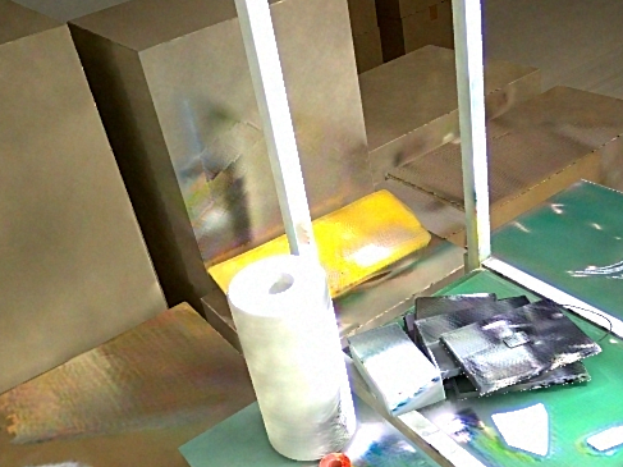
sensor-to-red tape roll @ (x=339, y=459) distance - 120 cm.
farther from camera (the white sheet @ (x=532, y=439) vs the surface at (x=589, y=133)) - The surface at (x=589, y=133).
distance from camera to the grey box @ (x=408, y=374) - 127 cm.
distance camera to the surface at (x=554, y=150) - 274 cm.
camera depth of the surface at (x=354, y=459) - 122 cm.
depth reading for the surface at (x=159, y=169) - 196 cm.
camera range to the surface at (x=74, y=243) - 190 cm.
